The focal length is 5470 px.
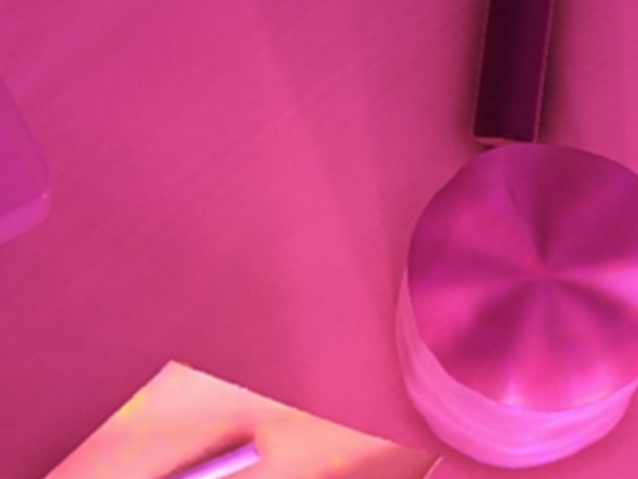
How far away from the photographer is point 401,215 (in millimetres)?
2111

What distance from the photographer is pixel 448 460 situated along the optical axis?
6.888 feet

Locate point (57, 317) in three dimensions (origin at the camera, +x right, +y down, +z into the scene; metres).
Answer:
(-0.101, 0.030, 2.106)

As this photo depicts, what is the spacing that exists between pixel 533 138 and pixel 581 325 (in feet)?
0.766

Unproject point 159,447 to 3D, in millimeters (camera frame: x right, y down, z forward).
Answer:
(-58, 76, 2007)

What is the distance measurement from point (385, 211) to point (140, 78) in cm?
10.8

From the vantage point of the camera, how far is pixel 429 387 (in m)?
1.998

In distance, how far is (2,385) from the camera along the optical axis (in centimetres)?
210.3

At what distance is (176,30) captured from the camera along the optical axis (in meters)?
2.121

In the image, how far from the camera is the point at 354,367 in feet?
6.903

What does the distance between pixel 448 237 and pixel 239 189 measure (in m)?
0.241

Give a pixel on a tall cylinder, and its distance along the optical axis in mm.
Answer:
(549,332), 1874 mm

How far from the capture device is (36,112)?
83.32 inches

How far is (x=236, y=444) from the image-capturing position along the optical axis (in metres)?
2.007
